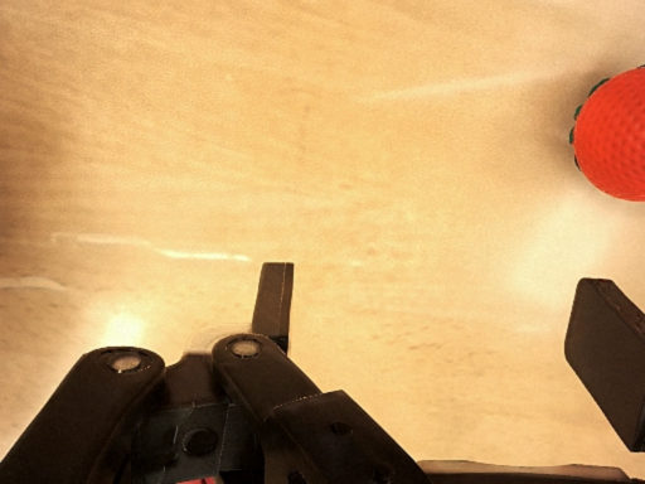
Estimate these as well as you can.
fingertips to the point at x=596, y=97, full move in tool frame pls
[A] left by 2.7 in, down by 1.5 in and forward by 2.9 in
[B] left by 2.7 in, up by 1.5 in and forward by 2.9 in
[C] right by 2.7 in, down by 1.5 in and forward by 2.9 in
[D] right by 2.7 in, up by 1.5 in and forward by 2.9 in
[D]
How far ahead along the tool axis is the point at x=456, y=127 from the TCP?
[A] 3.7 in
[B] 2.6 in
[A]
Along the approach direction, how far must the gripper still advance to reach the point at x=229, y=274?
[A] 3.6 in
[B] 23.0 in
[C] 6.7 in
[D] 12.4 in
[A]
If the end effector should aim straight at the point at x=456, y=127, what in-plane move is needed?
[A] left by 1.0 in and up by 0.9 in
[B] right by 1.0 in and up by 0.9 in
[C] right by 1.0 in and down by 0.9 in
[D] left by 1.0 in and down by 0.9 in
[B]
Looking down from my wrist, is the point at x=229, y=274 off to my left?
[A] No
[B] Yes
[B]
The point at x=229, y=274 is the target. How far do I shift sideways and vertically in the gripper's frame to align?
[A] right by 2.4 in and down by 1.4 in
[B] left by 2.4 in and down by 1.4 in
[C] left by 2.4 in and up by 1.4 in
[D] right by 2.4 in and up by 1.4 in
[B]
